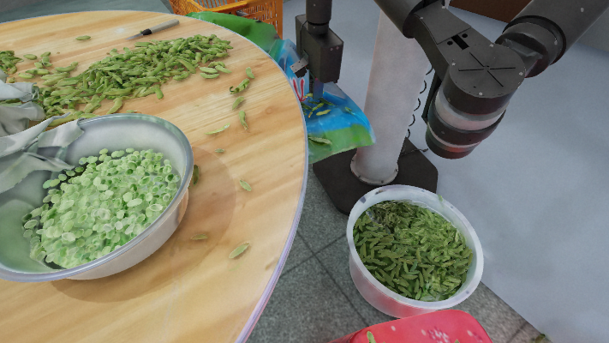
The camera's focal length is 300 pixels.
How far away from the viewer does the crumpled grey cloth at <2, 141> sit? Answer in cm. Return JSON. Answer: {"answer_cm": 36.6}
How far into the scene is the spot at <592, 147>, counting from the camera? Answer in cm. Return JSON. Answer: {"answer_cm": 151.1}
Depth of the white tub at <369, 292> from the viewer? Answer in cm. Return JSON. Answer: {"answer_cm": 96.1}
